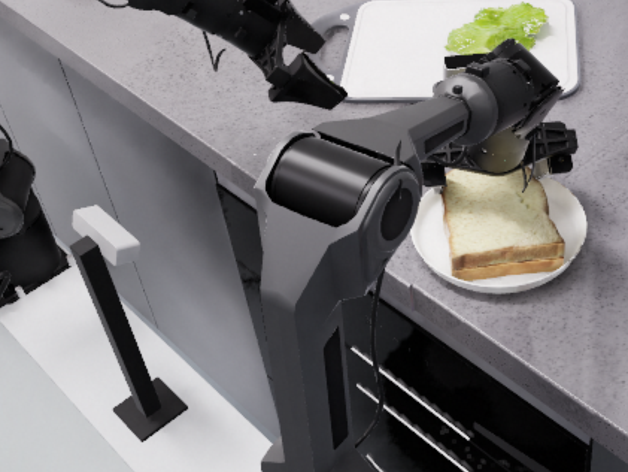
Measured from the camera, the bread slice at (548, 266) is 992 mm away.
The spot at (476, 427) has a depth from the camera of 1112 mm.
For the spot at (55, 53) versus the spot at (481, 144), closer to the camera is the spot at (481, 144).
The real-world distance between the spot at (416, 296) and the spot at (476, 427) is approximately 191 mm.
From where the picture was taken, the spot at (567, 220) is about 1046 mm away.
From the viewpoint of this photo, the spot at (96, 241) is 911 mm away.
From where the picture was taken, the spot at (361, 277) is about 657 mm away.
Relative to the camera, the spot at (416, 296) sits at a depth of 1023 mm.
